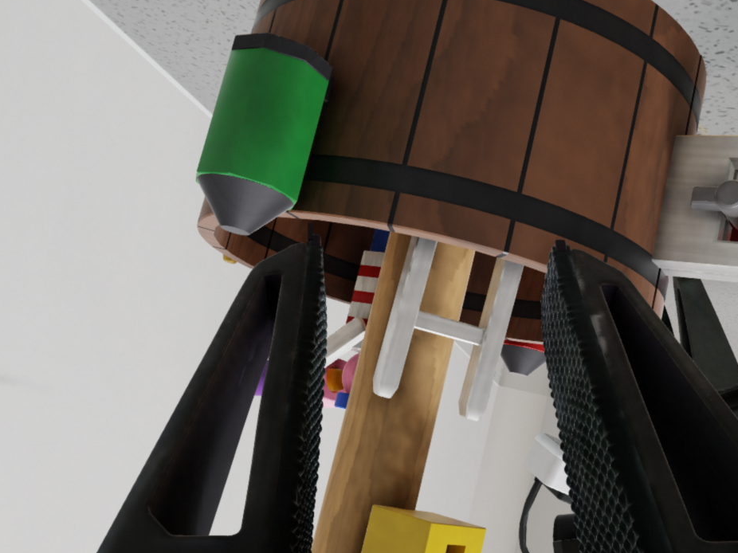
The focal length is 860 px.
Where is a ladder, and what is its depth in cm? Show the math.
Pixel: (417, 261)
Endpoints: (390, 313), (503, 343)
Size in pixels = sqrt((503 - 390)^2 + (343 - 313)^2) = 117 px
True size: about 2.3 cm
Depth = focal length * true size / size in pixels = 860 * 2.3 / 117 = 16.9 cm
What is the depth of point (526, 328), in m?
0.23
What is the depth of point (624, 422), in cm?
8.8
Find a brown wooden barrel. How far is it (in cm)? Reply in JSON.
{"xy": [510, 101], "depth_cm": 15.0}
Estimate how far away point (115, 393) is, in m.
0.59
